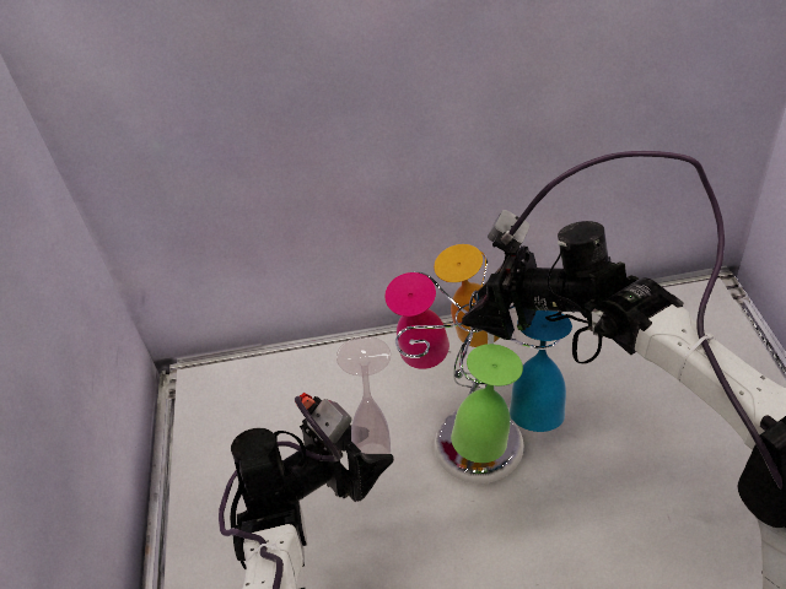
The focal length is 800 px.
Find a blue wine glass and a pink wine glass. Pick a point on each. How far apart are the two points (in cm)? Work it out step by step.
Blue wine glass: at (537, 387), depth ≈ 115.3 cm
Pink wine glass: at (407, 287), depth ≈ 119.5 cm
Offset in the image plane ≈ 23.5 cm
Depth offset = 119.5 - 115.3 = 4.2 cm
Straight-line distance = √(offset in the image plane² + depth offset²) = √(23.5² + 4.2²) = 23.9 cm
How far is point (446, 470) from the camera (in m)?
1.361
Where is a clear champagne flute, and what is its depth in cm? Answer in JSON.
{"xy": [367, 351], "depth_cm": 103.4}
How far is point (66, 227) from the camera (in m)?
1.264
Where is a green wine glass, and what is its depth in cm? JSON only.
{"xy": [490, 361], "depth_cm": 109.3}
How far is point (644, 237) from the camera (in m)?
1.569
